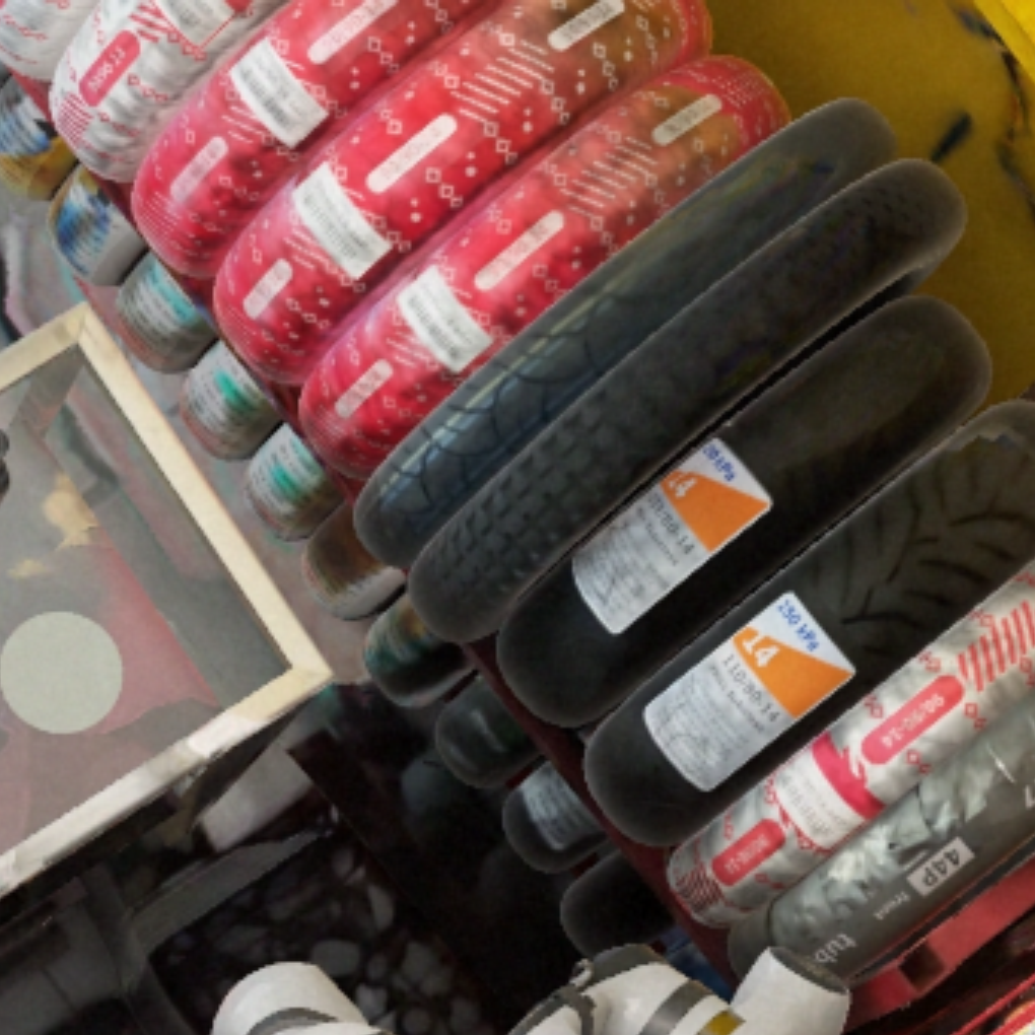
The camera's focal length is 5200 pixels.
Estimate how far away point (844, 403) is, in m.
4.319
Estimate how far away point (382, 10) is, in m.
4.307
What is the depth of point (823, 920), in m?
4.321
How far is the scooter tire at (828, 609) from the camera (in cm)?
430.5
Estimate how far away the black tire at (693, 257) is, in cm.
438.6
